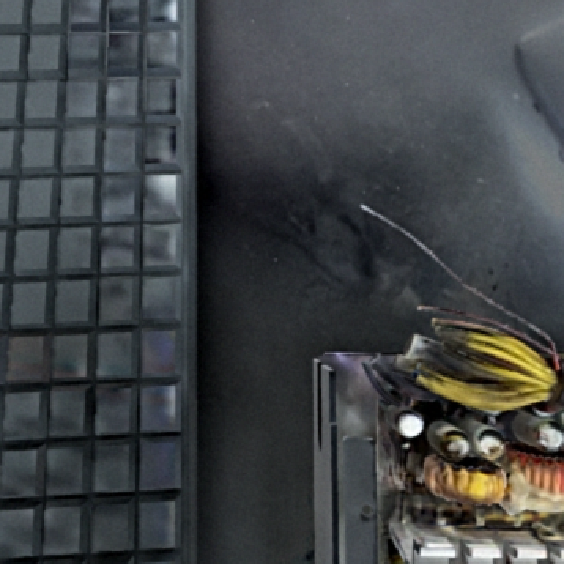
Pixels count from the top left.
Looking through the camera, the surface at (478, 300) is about 8.7in away.
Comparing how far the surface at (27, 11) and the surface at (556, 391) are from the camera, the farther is the surface at (27, 11).
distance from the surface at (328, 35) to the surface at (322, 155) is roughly 2.2in
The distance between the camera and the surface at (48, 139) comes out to 8.3in.
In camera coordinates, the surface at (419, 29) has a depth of 9.2in.
